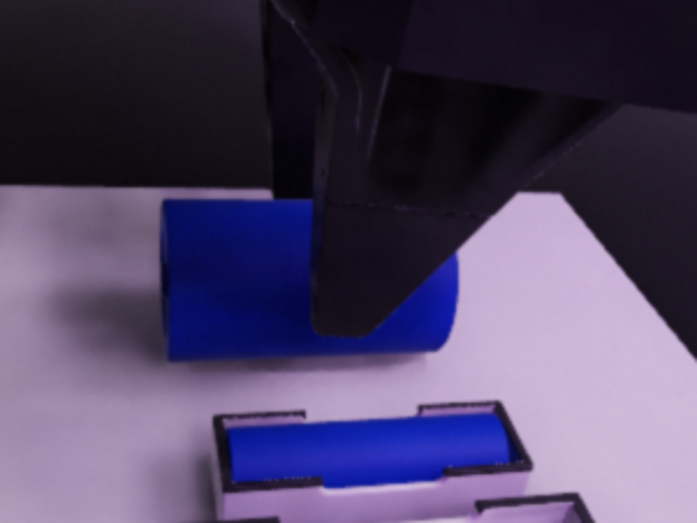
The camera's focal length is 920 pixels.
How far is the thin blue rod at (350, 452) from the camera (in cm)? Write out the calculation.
Physical size ≈ 4.9 cm
Edges: (229, 460), (506, 444)
Apparent size = √((506 - 229)² + (460 - 444)²) = 277 px
Distance from the camera = focal length × physical size / apparent size = 920 × 4.9 / 277 = 16.3 cm
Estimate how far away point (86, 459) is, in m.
0.17
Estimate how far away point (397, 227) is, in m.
0.15
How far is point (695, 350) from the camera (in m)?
0.23
